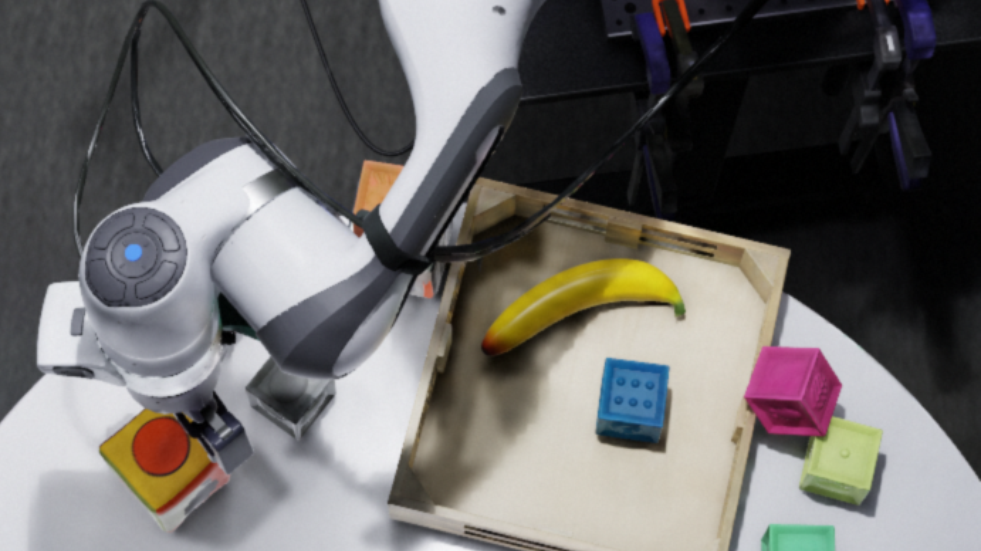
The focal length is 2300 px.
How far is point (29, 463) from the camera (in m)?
1.970
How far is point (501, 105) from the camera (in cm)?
150.4
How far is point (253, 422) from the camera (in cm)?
198.2
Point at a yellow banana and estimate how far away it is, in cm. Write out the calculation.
Location: (533, 313)
Endpoints: (497, 318), (671, 281)
Size in pixels = √((671 - 497)² + (318 - 281)²) = 178 px
Actual size ≈ 15.6 cm
Depth = focal length × actual size / size in pixels = 2300 × 15.6 / 178 = 201.6 cm
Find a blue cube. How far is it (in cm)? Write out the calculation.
Location: (639, 401)
Endpoints: (599, 396), (665, 404)
Size in pixels = √((665 - 599)² + (404 - 396)²) = 66 px
Actual size ≈ 5.6 cm
Depth = focal length × actual size / size in pixels = 2300 × 5.6 / 66 = 195.2 cm
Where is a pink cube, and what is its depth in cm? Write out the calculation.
Location: (775, 392)
Endpoints: (746, 388), (838, 393)
Size in pixels = √((838 - 746)² + (393 - 388)²) = 92 px
Actual size ≈ 8.1 cm
Depth = focal length × actual size / size in pixels = 2300 × 8.1 / 92 = 202.5 cm
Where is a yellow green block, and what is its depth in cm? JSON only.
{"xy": [848, 445], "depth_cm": 191.8}
